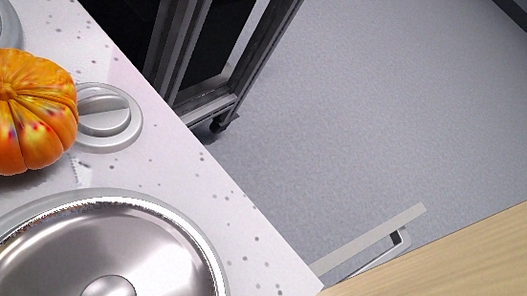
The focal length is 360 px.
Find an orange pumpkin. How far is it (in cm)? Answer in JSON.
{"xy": [25, 82], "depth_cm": 17.5}
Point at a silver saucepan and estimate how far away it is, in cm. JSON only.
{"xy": [180, 222], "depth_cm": 16.7}
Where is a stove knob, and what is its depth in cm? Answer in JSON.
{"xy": [98, 121], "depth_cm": 21.8}
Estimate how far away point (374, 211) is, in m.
1.077
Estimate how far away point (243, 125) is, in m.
1.018
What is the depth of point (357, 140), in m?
1.218
